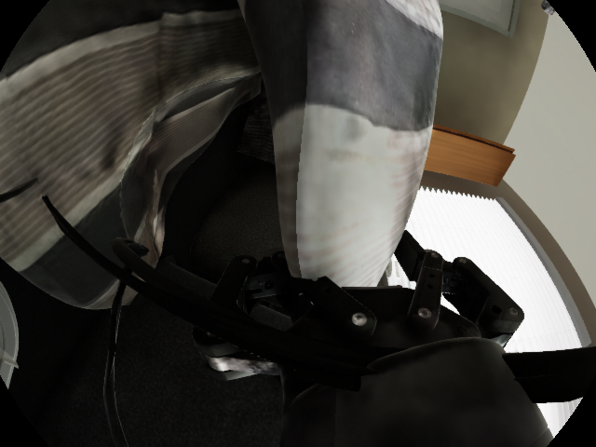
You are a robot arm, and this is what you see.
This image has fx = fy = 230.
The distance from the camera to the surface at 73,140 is 76 millimetres.
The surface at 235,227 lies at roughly 453 millimetres from the camera.
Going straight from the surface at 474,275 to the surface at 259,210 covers 431 millimetres.
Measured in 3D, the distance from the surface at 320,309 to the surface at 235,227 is 396 millimetres.
